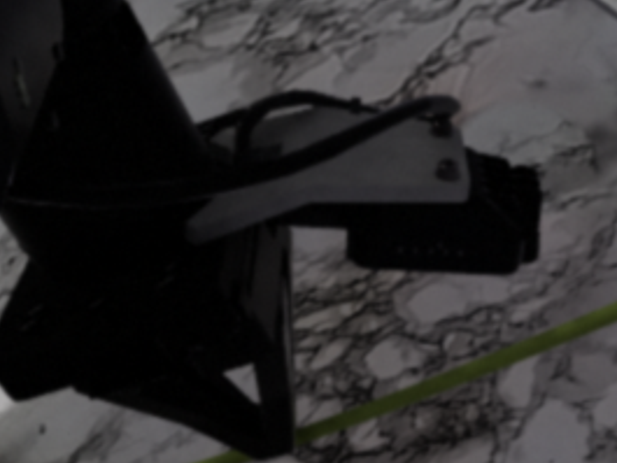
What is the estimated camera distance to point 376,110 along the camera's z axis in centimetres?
27.4

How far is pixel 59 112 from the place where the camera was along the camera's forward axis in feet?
0.738

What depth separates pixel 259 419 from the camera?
0.318 m

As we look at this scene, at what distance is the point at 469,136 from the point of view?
57.0 cm

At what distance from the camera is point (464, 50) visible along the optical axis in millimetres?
610

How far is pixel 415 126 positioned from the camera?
0.874ft

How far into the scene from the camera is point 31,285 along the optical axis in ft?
0.865

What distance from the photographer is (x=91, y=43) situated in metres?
0.225

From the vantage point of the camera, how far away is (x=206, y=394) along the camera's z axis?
0.305m
